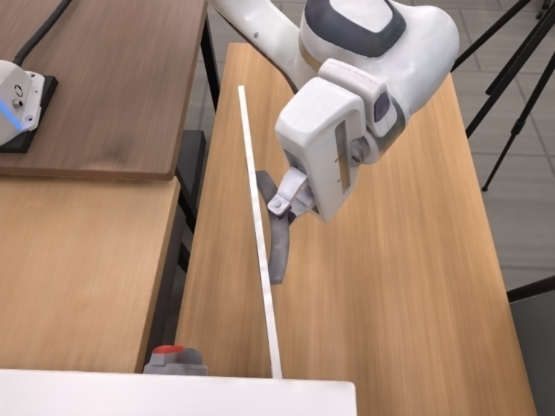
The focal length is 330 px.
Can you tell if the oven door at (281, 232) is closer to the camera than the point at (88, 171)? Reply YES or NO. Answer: YES.
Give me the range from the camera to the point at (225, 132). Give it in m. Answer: Roughly 0.800 meters.
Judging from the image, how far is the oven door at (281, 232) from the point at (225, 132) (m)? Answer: Roughly 0.524 meters.
